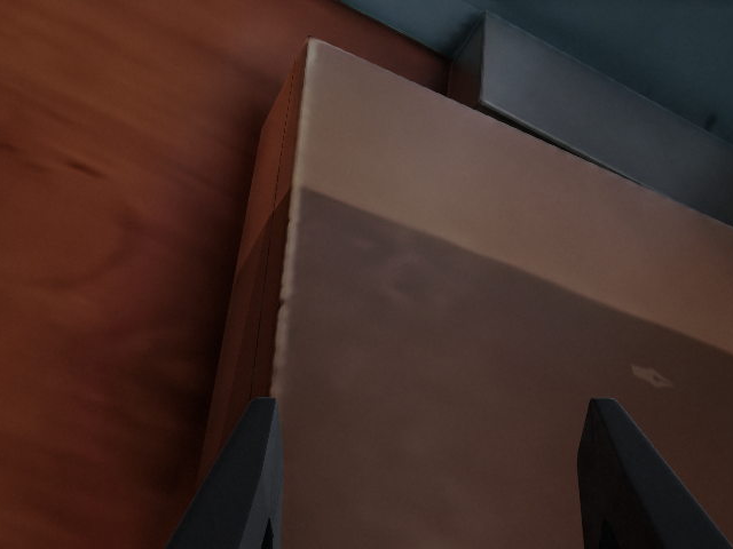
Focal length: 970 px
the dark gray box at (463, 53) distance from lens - 17 inches
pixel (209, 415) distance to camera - 10 inches
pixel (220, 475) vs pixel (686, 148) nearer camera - Pixel (220, 475)
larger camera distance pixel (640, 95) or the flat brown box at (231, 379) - Pixel (640, 95)
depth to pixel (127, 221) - 11 inches
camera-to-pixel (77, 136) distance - 12 inches
